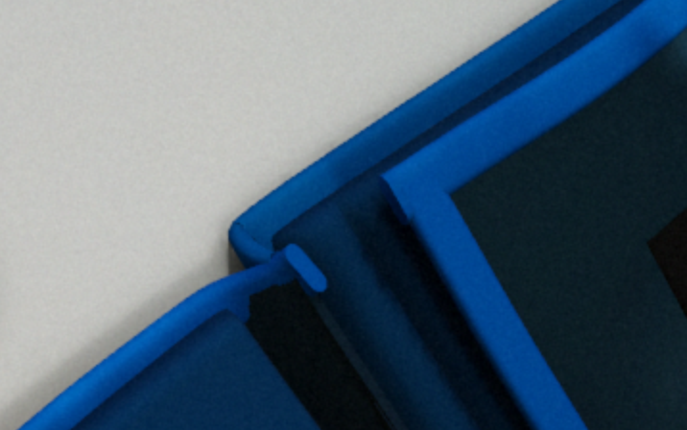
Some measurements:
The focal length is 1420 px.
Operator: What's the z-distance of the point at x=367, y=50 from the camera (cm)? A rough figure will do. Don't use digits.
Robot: Thirty-four centimetres
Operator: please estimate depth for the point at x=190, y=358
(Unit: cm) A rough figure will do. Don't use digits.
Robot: Twenty-nine centimetres
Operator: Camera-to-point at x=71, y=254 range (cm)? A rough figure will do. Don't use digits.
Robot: Thirty centimetres
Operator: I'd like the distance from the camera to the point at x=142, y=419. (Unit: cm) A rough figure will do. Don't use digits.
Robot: Twenty-eight centimetres
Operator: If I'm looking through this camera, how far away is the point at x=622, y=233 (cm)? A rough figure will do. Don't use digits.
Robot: Thirty-three centimetres
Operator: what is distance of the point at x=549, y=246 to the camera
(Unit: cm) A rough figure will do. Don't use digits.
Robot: Thirty-two centimetres
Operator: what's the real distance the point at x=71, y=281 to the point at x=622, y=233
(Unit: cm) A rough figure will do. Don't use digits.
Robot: Thirteen centimetres
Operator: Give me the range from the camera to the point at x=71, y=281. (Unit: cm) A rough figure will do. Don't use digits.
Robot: Thirty centimetres
